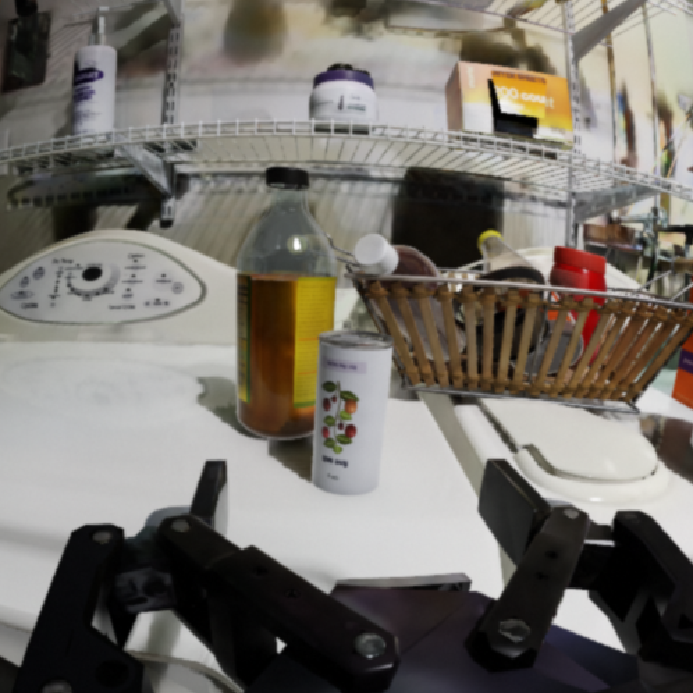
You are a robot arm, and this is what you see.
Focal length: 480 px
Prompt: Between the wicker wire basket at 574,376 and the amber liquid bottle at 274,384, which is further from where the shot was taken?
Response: wicker wire basket

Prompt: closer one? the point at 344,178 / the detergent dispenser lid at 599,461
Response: detergent dispenser lid at 599,461

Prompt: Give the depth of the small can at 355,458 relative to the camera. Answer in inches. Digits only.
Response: 10.1

